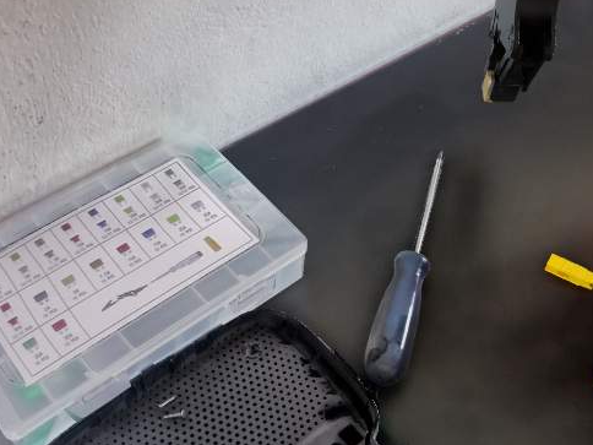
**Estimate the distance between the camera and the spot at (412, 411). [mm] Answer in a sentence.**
It's 433mm away.

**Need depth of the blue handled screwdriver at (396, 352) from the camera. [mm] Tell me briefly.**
Around 428mm.

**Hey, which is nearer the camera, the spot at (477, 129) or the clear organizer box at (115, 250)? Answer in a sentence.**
I'd say the clear organizer box at (115, 250).

